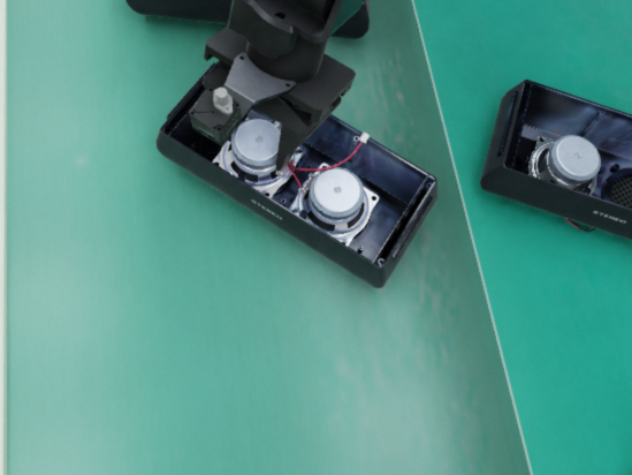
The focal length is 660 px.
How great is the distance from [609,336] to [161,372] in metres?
0.391

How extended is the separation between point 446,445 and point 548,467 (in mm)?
87

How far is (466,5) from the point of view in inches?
27.78

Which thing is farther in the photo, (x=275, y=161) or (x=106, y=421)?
(x=275, y=161)

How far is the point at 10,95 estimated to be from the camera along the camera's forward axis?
0.623 metres

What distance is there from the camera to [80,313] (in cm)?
55.6

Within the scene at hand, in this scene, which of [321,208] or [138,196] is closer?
[321,208]

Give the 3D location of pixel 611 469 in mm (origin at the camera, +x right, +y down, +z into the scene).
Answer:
(246, 193, 543)

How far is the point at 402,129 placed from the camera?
645 mm

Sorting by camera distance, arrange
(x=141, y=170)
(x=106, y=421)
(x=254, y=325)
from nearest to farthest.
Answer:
(x=106, y=421) → (x=254, y=325) → (x=141, y=170)

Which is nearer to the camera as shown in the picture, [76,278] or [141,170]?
[76,278]

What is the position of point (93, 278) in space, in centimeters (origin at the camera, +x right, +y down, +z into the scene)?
(-18.7, 3.4, 56.7)

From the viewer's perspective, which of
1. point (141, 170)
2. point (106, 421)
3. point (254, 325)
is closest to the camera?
point (106, 421)

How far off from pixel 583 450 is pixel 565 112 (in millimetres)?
305

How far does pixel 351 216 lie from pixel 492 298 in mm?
148

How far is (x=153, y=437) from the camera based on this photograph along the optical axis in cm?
52.5

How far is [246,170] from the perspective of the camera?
576 mm

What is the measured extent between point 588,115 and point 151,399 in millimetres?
463

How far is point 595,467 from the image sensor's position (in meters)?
0.542

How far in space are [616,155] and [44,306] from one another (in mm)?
544

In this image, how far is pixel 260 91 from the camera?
1.551ft

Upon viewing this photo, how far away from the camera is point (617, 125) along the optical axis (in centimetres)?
61.1

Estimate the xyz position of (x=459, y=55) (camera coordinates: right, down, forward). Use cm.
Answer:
(14.9, -18.7, 68.1)
